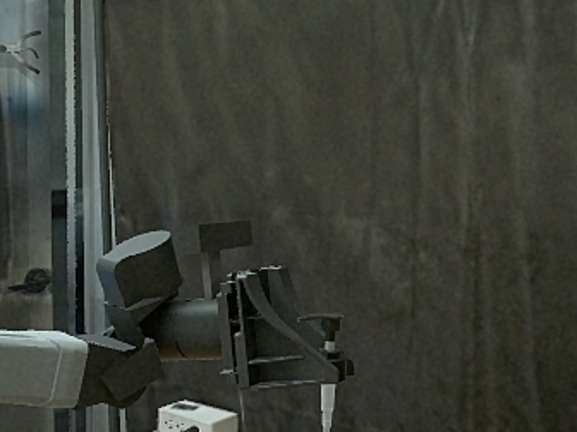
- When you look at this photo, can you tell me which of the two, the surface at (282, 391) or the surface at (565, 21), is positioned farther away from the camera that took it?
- The surface at (282, 391)
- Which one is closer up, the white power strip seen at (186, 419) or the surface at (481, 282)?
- The surface at (481, 282)
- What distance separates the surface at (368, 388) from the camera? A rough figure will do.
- 1.3 m
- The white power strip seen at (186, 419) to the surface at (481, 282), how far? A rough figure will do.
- 0.6 m
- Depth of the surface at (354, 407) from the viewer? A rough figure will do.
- 1.3 m
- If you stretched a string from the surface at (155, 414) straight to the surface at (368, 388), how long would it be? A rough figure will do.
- 0.5 m
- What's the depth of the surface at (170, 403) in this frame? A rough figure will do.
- 1.6 m
